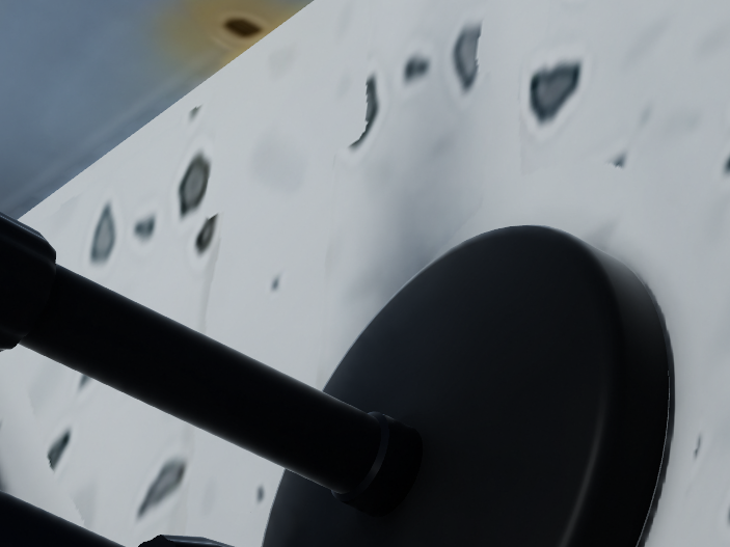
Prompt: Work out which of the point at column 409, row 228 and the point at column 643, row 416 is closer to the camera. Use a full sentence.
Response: Out of the point at column 409, row 228 and the point at column 643, row 416, closest to the camera is the point at column 643, row 416.

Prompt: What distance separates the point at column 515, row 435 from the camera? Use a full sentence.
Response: The z-distance from the camera to the point at column 515, row 435 is 65.6 cm.

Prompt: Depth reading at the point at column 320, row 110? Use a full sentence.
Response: The point at column 320, row 110 appears at a camera distance of 81.9 cm.

